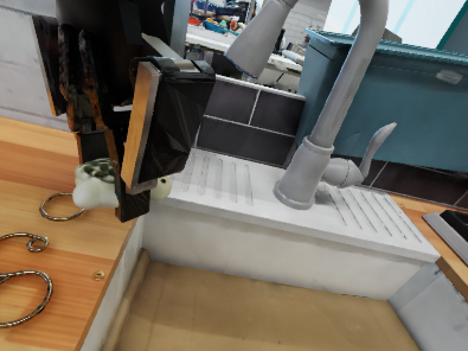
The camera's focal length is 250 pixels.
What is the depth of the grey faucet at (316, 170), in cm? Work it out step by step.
Real size ≈ 7.9 cm
Endpoints: (293, 208), (332, 146)
Apparent size = sqrt((332 - 293)^2 + (208 - 146)^2) = 73 px
Distance from the camera = focal length * real size / apparent size = 250 * 7.9 / 73 = 27.1 cm
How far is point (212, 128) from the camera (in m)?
0.337
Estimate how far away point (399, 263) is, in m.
0.297
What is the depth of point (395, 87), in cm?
25.5
